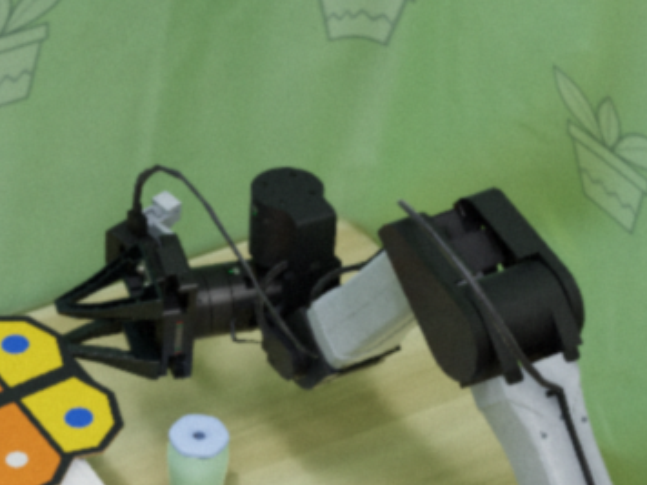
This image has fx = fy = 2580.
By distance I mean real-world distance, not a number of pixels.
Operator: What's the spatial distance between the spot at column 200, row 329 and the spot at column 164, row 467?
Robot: 0.13m
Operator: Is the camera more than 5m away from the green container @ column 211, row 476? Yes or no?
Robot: No
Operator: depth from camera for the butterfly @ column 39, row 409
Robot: 1.93m
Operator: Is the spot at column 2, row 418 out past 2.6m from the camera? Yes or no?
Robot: No
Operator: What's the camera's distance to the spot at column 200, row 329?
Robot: 1.99m
